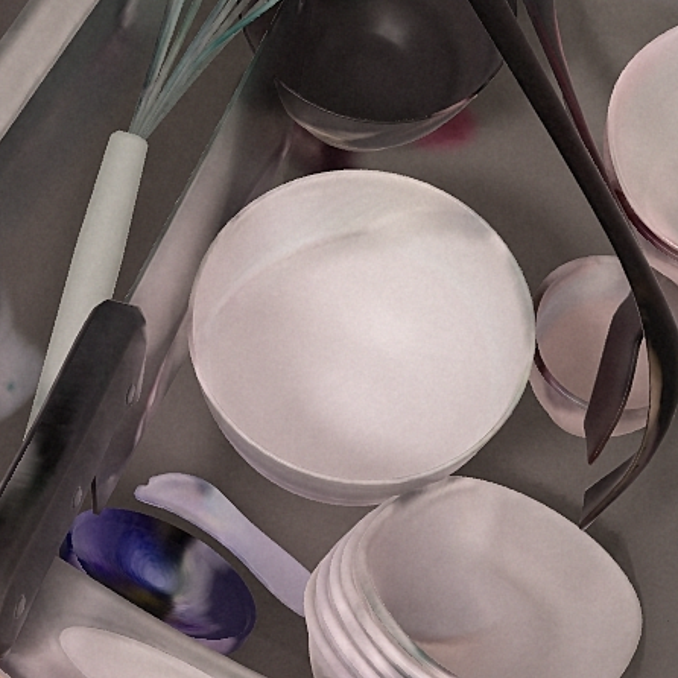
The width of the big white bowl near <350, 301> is 104 millimeters.
